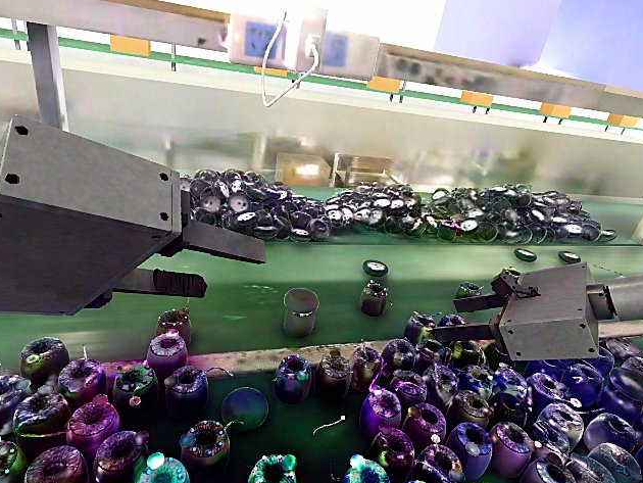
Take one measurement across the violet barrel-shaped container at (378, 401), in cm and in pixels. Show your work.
Physical span ≈ 4.9 cm
Opposite edges: (361, 408), (395, 396)
Span in the image = √((395 − 361)² + (408 − 396)²) = 36 px
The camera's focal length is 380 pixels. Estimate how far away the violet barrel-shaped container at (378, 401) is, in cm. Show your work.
Distance from the camera = focal length × physical span ÷ span in the image = 380 × 4.9 ÷ 36 = 51.7 cm
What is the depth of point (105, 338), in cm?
58.6
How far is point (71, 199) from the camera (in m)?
0.18
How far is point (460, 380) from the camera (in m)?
0.57
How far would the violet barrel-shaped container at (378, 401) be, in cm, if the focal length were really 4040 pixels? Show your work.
Distance from the camera = focal length × physical span ÷ span in the image = 4040 × 4.9 ÷ 36 = 549.9 cm
